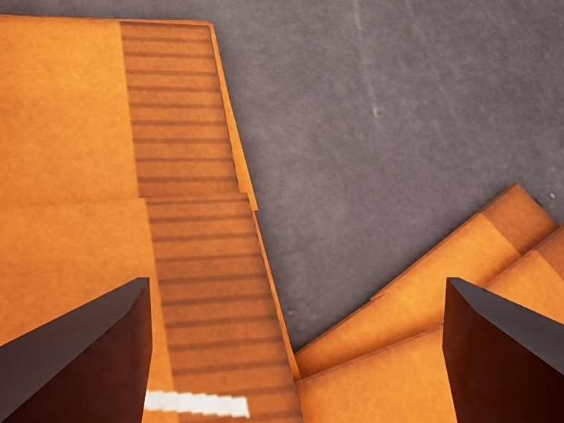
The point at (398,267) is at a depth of 284mm.
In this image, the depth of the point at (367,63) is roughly 327mm.
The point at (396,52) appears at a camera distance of 335mm.
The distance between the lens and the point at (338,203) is 289mm.
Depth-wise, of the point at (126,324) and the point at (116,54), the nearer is the point at (126,324).
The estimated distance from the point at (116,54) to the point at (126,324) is 199mm.
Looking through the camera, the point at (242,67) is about 307mm away.
